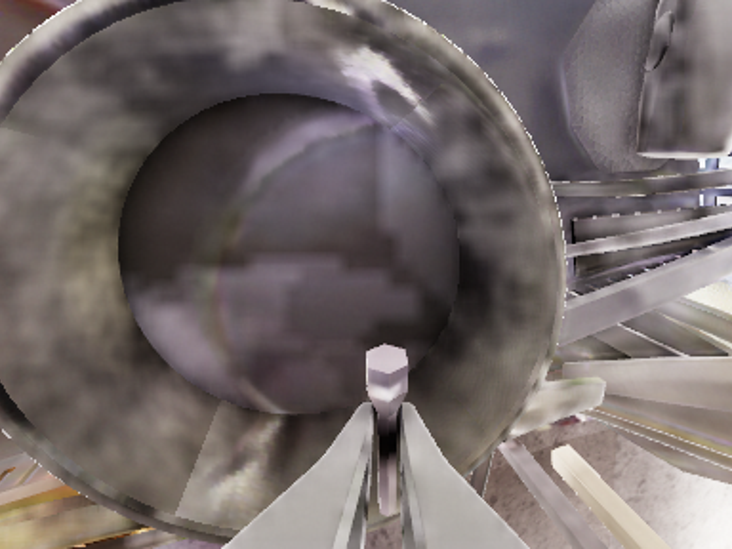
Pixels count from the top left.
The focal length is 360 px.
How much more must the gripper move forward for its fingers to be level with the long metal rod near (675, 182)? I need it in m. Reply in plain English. Roughly 0.224 metres ahead of the tips.
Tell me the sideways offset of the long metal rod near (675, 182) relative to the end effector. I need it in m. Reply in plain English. It's 0.233 metres right.
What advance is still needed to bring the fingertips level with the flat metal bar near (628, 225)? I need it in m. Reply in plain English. About 0.231 metres.
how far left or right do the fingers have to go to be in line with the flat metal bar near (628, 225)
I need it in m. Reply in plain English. 0.208 metres right to line up with the flat metal bar near (628, 225).
